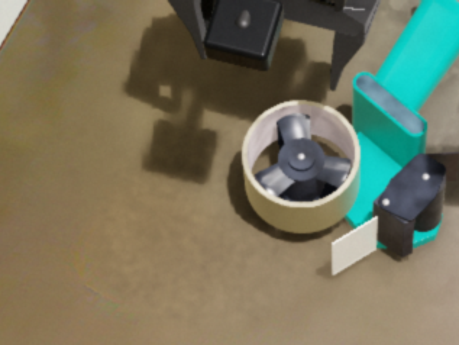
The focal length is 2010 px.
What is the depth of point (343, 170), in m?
1.440
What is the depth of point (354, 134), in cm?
144.3
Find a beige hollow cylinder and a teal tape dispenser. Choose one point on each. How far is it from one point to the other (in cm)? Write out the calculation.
Beige hollow cylinder: pixel (322, 125), depth ≈ 147.5 cm
Teal tape dispenser: pixel (406, 222), depth ≈ 141.6 cm
Difference in the image plane ≈ 9.7 cm
Depth difference = 147.5 − 141.6 = 5.9 cm
Straight-line distance = √(difference in the image plane² + depth difference²) = √(9.7² + 5.9²) = 11.4 cm
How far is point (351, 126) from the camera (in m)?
1.445
